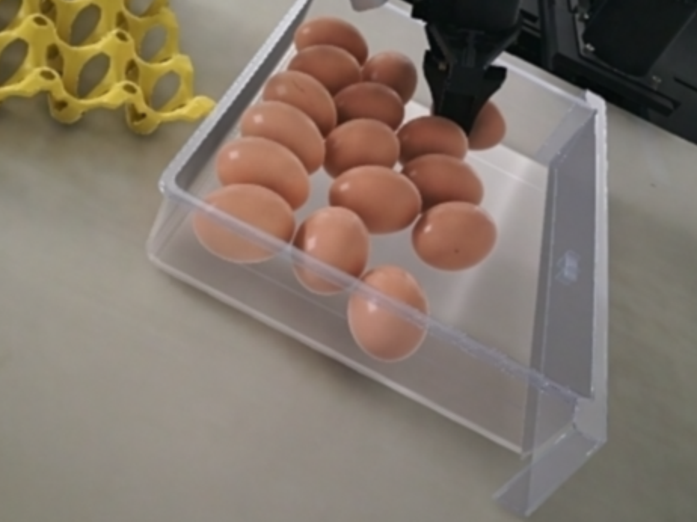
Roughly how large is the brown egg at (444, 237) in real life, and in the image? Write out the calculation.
Physical size ≈ 5.3 cm
Edge pixels: (410, 237), (497, 237)
Size in the image = 497 - 410 = 87 px
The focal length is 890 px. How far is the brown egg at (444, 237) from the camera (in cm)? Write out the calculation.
Depth = focal length * physical size / size in the image = 890 * 5.3 / 87 = 54.2 cm
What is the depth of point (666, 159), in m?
0.810
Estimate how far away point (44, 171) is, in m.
0.494
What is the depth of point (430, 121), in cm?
59.6
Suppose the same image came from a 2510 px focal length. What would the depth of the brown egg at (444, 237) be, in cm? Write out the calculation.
Depth = focal length * physical size / size in the image = 2510 * 5.3 / 87 = 152.9 cm
